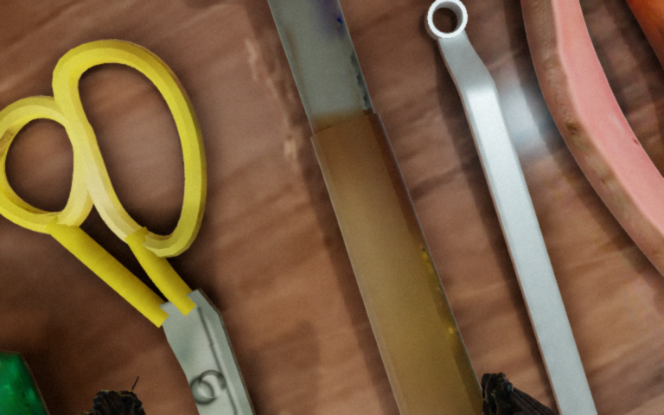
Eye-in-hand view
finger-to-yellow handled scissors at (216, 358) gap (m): 0.106
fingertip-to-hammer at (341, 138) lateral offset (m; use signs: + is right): 0.010
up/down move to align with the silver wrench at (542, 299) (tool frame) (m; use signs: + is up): -0.032
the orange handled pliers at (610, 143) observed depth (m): 0.179
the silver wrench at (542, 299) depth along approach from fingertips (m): 0.084
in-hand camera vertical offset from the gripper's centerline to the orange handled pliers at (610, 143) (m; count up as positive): 0.024
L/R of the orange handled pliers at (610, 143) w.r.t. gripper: right
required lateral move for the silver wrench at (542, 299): right
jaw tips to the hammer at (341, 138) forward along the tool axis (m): 0.089
